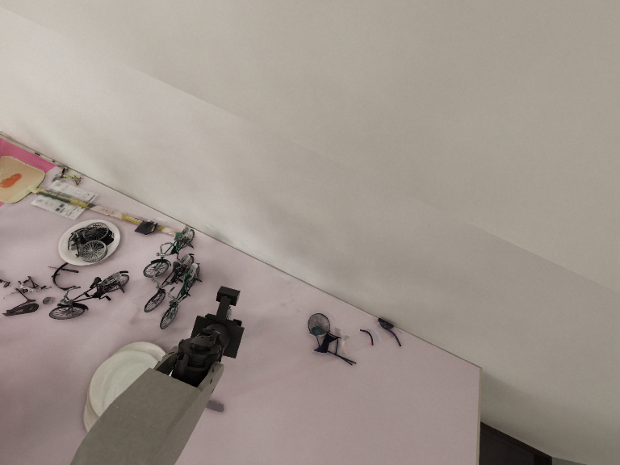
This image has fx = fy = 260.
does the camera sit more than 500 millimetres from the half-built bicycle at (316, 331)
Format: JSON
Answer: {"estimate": true}
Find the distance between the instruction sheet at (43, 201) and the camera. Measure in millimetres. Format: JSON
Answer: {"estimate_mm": 798}
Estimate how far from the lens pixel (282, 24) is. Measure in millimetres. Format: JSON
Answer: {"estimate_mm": 297}
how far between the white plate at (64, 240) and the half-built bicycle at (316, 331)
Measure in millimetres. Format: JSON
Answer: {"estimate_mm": 759}
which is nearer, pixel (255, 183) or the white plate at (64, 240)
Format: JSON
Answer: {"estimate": "pixel (255, 183)"}
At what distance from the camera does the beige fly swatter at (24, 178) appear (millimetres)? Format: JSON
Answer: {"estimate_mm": 822}
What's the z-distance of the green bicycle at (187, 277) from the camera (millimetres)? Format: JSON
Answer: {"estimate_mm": 682}
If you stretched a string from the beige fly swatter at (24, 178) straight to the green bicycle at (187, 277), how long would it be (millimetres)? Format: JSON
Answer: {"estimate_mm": 654}
